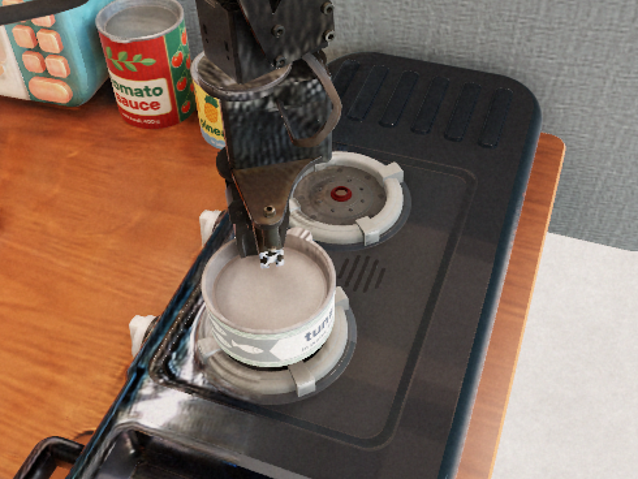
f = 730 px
the short grey tuna can at (x=285, y=309) distance from viewpoint (cm) ... 36
depth reading for the spot at (x=465, y=221) (cm) ... 45
Euclidean the red tomato sauce can at (x=149, y=96)–the short grey tuna can at (x=285, y=309) (cm) ... 28
the spot at (x=13, y=39) camera range (cm) ... 57
true distance the spot at (x=276, y=177) to the spot at (x=465, y=221) (cm) ... 17
farther target (the spot at (x=474, y=366), the red tomato sauce can at (x=149, y=96)) ... red tomato sauce can at (x=149, y=96)
the spot at (x=276, y=177) distance from lens (cm) ... 32
distance between the spot at (x=159, y=267) and the spot at (x=13, y=39) (cm) ... 23
